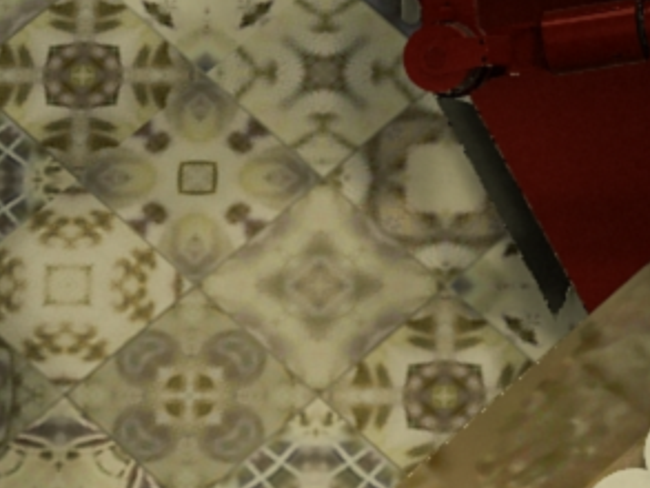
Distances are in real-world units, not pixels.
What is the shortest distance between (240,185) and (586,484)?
119.6cm

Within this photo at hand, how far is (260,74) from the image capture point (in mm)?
5925

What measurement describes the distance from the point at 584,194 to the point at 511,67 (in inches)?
32.10

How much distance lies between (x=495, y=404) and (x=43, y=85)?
1.285 metres

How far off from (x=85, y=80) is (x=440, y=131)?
41.7 centimetres

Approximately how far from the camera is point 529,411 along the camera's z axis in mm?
4780

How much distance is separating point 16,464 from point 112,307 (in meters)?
0.224

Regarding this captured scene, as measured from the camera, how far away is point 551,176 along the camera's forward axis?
217.52 inches

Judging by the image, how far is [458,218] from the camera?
19.092 ft

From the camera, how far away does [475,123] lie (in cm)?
572.1

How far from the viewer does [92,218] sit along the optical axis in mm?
5833

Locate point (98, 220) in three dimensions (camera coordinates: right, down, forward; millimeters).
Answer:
(-257, -27, 5831)

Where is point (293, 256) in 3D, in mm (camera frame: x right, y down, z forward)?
(-35, 14, 5800)

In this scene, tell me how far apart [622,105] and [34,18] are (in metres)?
0.784

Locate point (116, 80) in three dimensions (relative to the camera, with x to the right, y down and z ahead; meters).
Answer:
(-0.241, -0.188, 5.928)

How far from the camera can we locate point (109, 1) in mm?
5984

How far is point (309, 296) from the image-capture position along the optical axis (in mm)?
5773

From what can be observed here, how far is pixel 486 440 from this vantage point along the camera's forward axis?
187.65 inches
